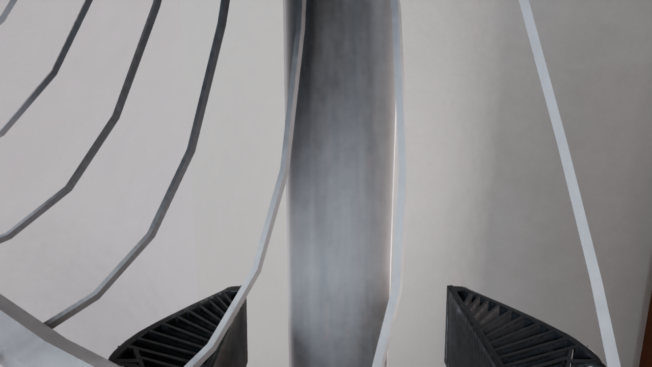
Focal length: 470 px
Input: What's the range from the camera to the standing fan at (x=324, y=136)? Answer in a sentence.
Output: The camera's distance to the standing fan at (x=324, y=136) comes out to 4.7 inches.
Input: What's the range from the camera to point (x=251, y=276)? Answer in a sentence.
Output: The camera's distance to point (x=251, y=276) comes out to 4.1 inches.
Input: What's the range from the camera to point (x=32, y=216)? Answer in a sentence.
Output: The camera's distance to point (x=32, y=216) comes out to 5.0 inches.
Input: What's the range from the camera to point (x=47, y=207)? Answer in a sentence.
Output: The camera's distance to point (x=47, y=207) comes out to 5.1 inches.
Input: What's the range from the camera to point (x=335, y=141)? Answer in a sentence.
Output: The camera's distance to point (x=335, y=141) comes out to 4.7 inches.
